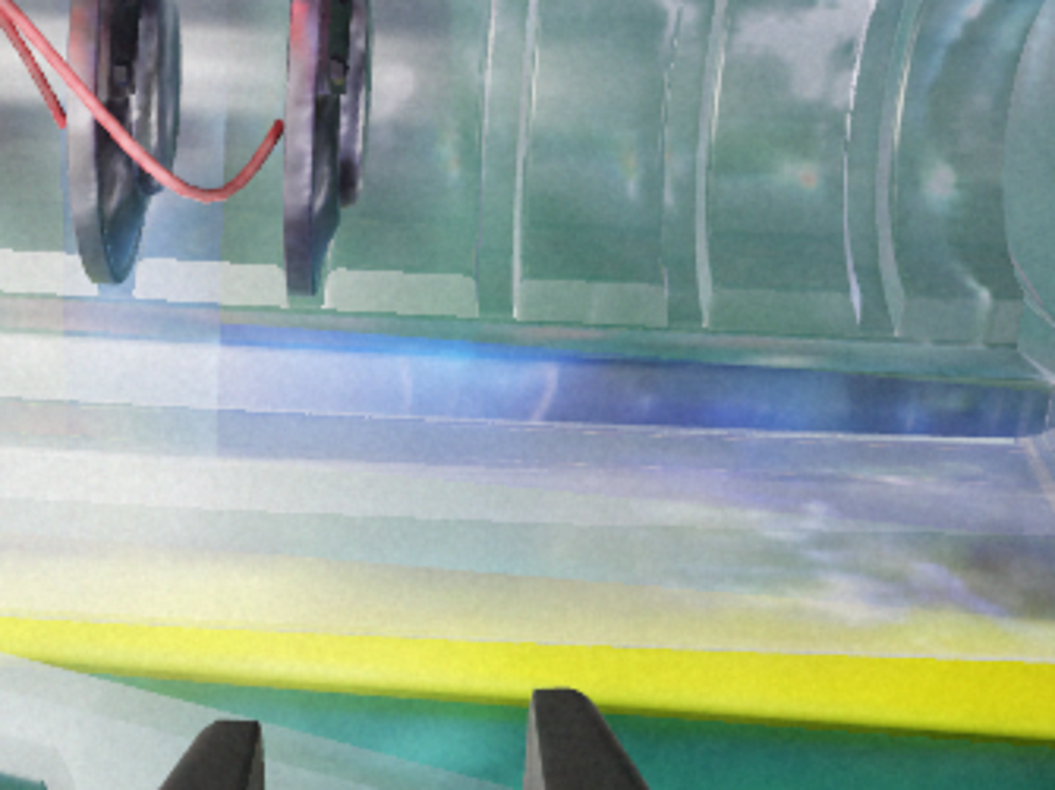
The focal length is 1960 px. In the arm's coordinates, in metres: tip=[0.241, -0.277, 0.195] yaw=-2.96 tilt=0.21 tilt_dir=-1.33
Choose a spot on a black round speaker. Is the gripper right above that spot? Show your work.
Black round speaker: at (344, 26)
Spot straight below the gripper: (424, 261)
Gap right in the image ≈ -0.007 m
Gap up in the image ≈ 0.026 m
Image right, in the arm's axes = (cos(yaw), sin(yaw)) = (cos(-2.96), sin(-2.96)) = (-0.984, -0.181)
Image up, in the arm's axes = (-sin(yaw), cos(yaw)) = (0.181, -0.984)
Move = gap right × image right + gap up × image up = -0.007 × (-0.984, -0.181) + 0.026 × (0.181, -0.984) = (0.012, -0.024) m
New position = tip + move = (0.241, -0.277) + (0.012, -0.024) = (0.253, -0.301) m
Distance to move = √(0.012² + (-0.024)²) = 0.027 m
Lined up (within 0.02 m)? 0.027 ≥ 0.02, so no
